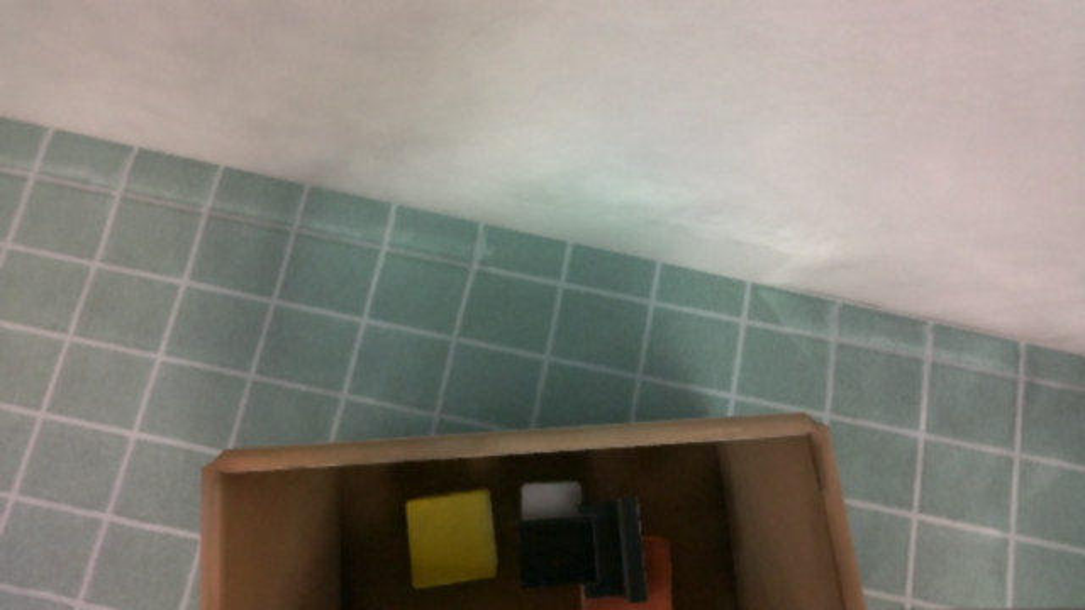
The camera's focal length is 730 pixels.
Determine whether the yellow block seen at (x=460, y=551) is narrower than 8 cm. yes
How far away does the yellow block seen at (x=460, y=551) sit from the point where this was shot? Estimated at 12.0 in.
